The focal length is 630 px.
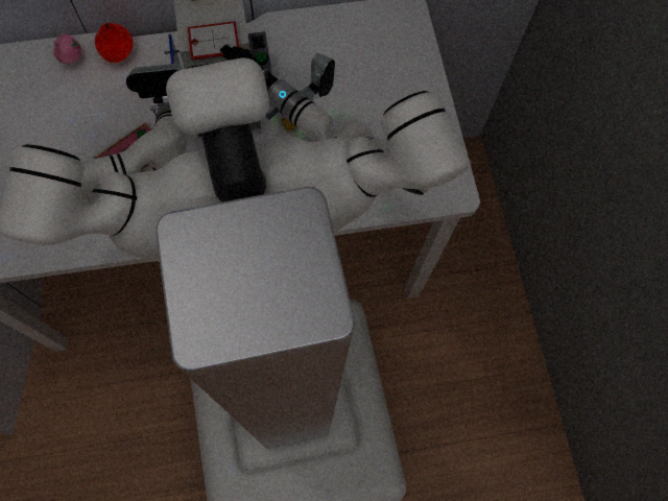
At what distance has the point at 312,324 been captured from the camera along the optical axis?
1.911 ft

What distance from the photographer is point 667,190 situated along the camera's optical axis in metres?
1.27

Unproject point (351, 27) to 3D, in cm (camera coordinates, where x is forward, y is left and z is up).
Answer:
(153.9, -4.2, 54.1)

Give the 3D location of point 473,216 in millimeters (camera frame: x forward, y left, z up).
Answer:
(2181, -477, 116)

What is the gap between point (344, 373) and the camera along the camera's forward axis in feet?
5.45

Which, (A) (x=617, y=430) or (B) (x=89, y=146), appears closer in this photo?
(B) (x=89, y=146)

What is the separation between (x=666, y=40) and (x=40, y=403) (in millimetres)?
1890

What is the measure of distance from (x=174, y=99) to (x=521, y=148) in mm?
1448

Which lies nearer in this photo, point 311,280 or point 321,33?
point 311,280

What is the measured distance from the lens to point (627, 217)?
1.42 m

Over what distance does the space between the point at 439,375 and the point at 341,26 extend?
107.9 cm

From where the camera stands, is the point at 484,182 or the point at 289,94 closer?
the point at 289,94

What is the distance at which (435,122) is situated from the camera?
2.512 ft

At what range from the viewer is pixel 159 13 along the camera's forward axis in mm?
1497

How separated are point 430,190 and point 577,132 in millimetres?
475

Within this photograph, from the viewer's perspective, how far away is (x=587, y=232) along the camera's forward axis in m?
1.62

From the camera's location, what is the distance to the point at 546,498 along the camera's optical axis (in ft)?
6.11
